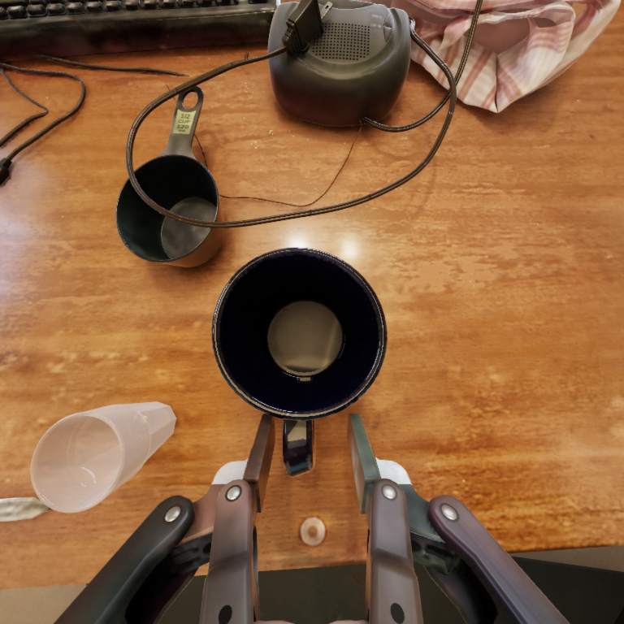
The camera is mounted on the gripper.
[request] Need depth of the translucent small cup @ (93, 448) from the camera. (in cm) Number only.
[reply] 15.0
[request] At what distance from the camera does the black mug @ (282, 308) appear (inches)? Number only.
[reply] 7.7
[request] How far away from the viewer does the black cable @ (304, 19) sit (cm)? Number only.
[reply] 17.4
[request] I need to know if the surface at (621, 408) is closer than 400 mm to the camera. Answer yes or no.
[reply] yes
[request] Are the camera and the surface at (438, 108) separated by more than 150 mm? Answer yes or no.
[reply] yes
